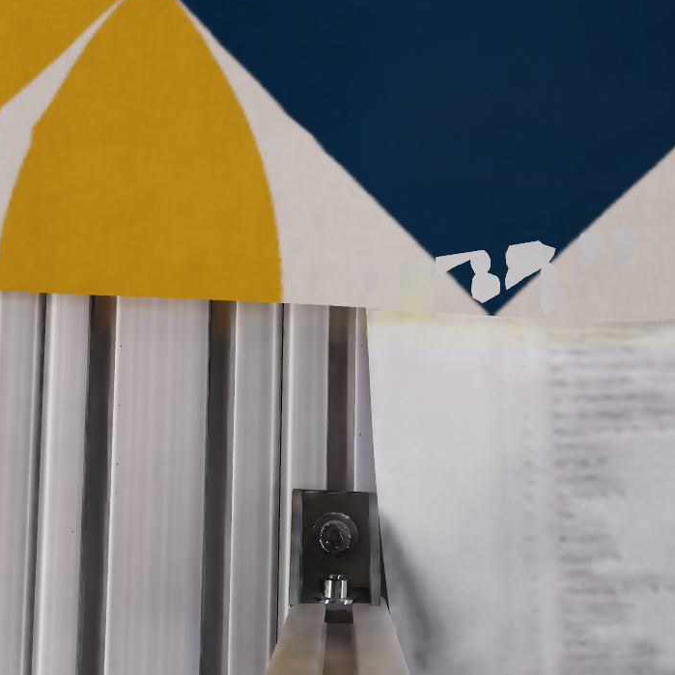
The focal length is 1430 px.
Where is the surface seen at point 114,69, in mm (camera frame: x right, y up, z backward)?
(-75, 91, -481)

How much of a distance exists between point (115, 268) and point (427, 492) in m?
0.13

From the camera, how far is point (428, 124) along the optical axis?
479 mm

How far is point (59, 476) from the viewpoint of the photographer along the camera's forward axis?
469 millimetres

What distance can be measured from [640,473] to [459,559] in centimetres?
6.4

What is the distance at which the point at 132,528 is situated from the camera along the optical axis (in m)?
0.47

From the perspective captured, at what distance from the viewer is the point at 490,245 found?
473 mm

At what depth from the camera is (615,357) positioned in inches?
18.23

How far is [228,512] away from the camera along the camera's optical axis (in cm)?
47.8

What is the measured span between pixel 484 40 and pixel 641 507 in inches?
6.43

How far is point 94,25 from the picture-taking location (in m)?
0.48

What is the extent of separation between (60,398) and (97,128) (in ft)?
0.30

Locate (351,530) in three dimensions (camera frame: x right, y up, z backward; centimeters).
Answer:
(0.5, -6.2, -46.2)

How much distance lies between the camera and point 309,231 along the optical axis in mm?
473

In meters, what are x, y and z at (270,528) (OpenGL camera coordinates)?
(-0.022, -0.062, -0.469)

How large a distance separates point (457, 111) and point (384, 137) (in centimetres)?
2.6

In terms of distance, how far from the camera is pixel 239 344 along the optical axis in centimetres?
47.4

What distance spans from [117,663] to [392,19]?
23.2 centimetres
